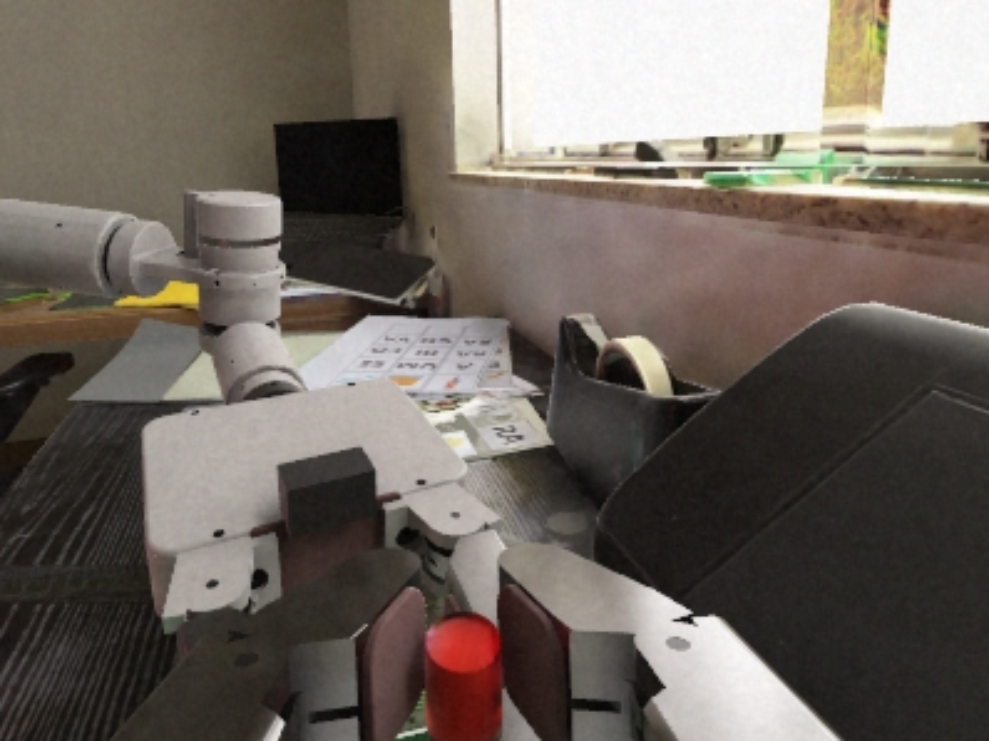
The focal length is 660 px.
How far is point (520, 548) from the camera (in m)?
0.19
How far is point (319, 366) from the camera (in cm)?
74.2
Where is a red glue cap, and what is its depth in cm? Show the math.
Pixel: (470, 640)
Endpoints: (425, 687), (501, 687)
Apparent span = 501 − 425 = 76 px
True span ≈ 1.9 cm
Depth = focal length × true span ÷ apparent span = 660 × 1.9 ÷ 76 = 16.5 cm
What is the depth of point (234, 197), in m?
0.52
